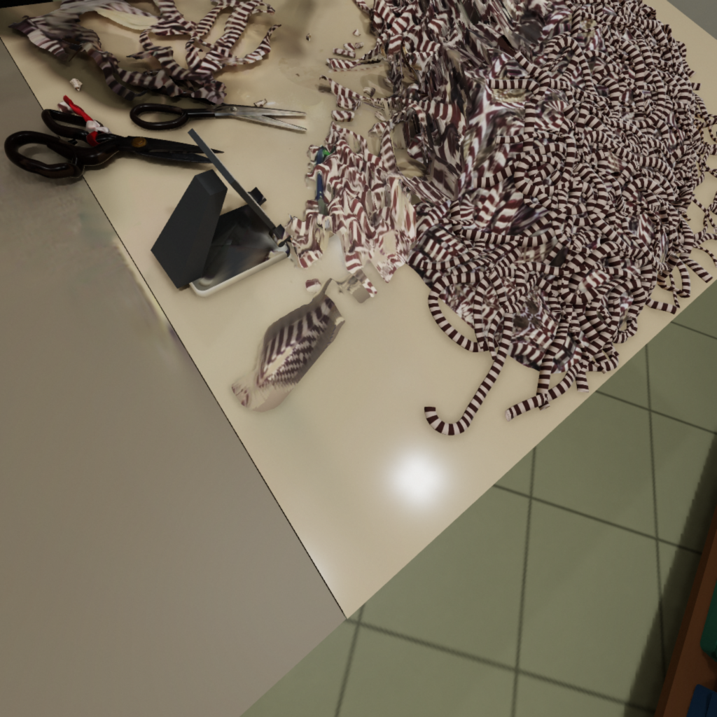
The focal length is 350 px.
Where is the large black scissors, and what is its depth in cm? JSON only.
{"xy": [103, 144], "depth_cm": 38.1}
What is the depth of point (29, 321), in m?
0.32
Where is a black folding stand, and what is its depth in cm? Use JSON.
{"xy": [217, 252], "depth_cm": 36.9}
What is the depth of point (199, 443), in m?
0.31
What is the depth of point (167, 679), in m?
0.25
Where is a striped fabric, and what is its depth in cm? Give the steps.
Position in the image: (285, 342)
Opposite edges: (241, 404), (330, 298)
Size in the image = sqrt((330 - 241)^2 + (404 - 298)^2) = 138 px
Real size ≈ 14.4 cm
Depth = focal length * real size / size in the image = 350 * 14.4 / 138 = 36.5 cm
